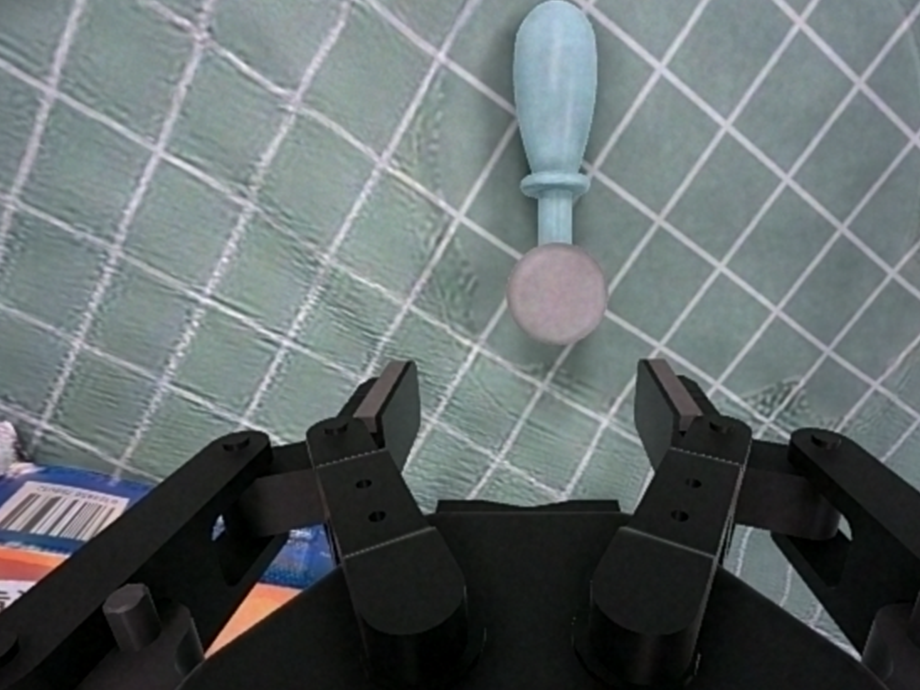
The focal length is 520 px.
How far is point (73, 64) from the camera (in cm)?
19.4
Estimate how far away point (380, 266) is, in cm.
22.7
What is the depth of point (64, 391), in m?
0.24
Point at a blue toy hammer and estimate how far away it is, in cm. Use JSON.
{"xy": [557, 88], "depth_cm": 18.6}
